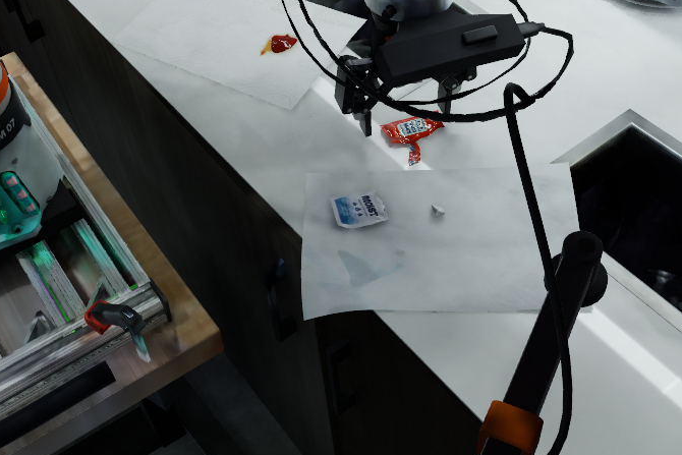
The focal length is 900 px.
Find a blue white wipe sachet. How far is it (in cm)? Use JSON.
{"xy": [349, 212], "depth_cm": 93.7}
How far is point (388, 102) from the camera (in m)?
0.89
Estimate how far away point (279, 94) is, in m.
1.07
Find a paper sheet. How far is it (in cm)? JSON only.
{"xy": [419, 247], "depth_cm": 90.7}
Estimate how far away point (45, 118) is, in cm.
123.0
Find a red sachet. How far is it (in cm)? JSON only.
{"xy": [401, 132], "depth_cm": 100.2}
